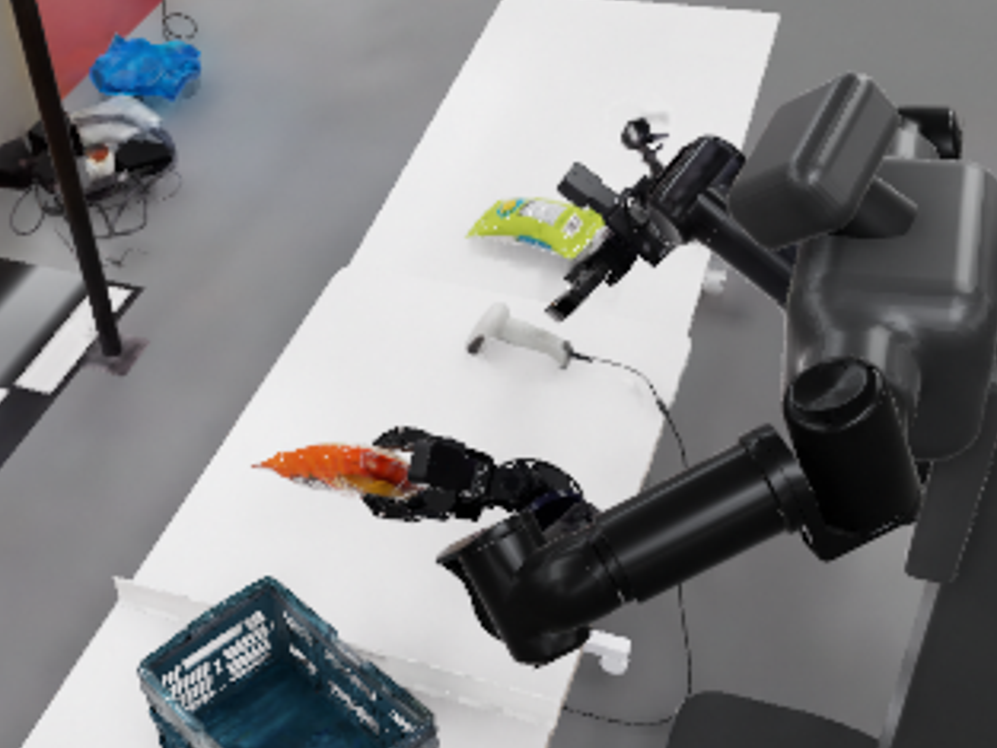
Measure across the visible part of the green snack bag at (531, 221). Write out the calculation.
Real span: about 20.0 cm
Opposite edges: (484, 212), (595, 234)
Apparent span = sqrt((595 - 484)^2 + (234 - 212)^2) = 113 px
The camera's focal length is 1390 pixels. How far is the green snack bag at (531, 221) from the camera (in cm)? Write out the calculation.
Distance from the camera = focal length * real span / apparent span = 1390 * 20.0 / 113 = 246.0 cm
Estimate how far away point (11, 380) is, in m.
3.35
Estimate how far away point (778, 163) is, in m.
1.19
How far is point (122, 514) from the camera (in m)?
3.01
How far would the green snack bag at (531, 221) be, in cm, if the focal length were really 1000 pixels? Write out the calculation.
Distance from the camera = focal length * real span / apparent span = 1000 * 20.0 / 113 = 177.0 cm
